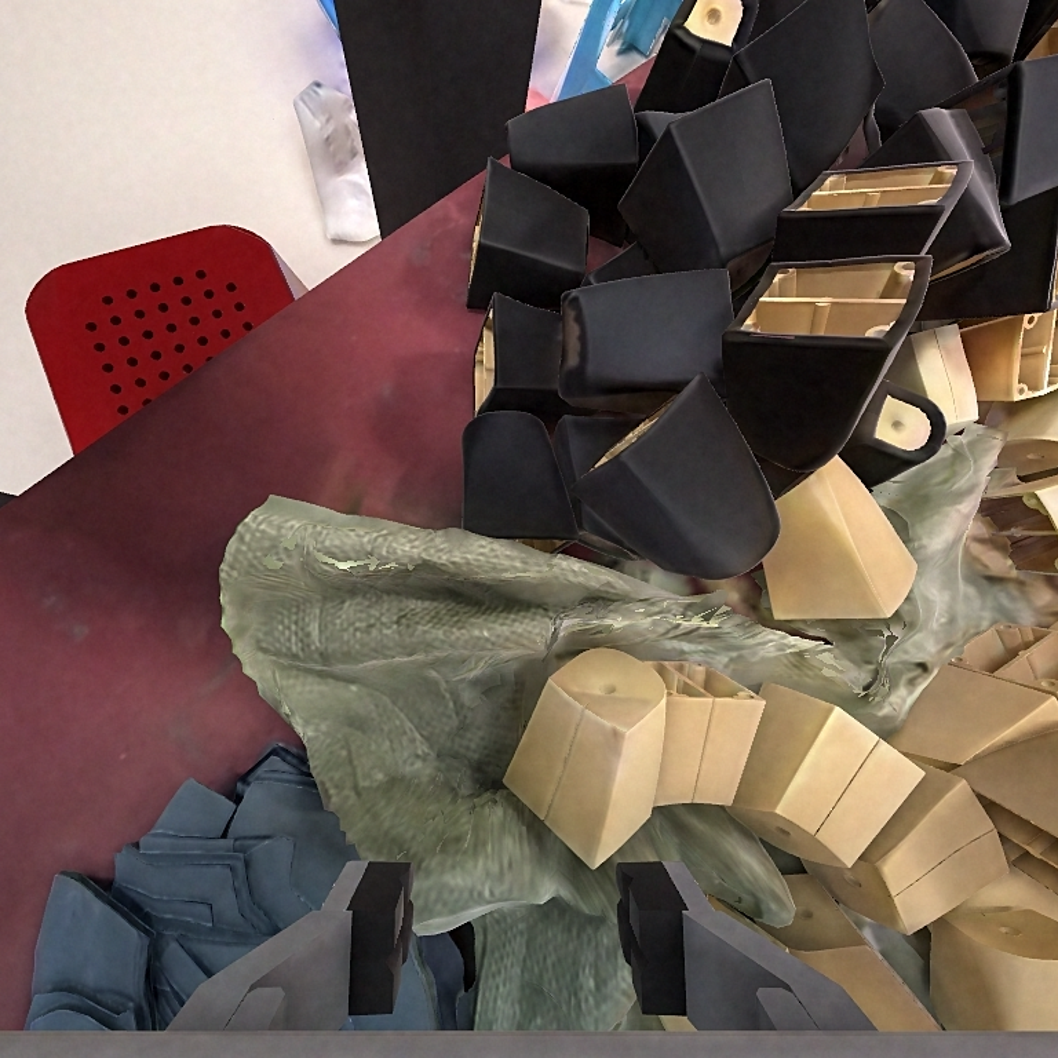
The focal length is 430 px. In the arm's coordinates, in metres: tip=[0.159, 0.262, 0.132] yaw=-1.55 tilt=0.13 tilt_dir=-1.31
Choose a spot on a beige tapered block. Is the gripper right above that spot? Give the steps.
Beige tapered block: pixel (605, 730)
Going straight down, the gripper lands at: (479, 720)
Offset right in the picture ≈ 0.049 m
Offset up in the picture ≈ 0.010 m, after correcting for the viewing angle (in raw pixels, the point is below the landing spot)
Picture right, in the arm's axes = (cos(yaw), sin(yaw)) = (cos(-1.55), sin(-1.55)) = (0.021, -1.000)
Picture up, in the arm's axes = (-sin(yaw), cos(yaw)) = (1.000, 0.021)
Move = offset right × picture right + offset up × picture up = 0.049 × (0.021, -1.000) + 0.010 × (1.000, 0.021) = (0.011, -0.049) m
Goal = tip + move = (0.159, 0.262) + (0.011, -0.049) = (0.170, 0.213) m
Length of the move = √(0.011² + (-0.049)²) = 0.050 m
Lined up (within 0.02 m)? 0.050 ≥ 0.02, so no
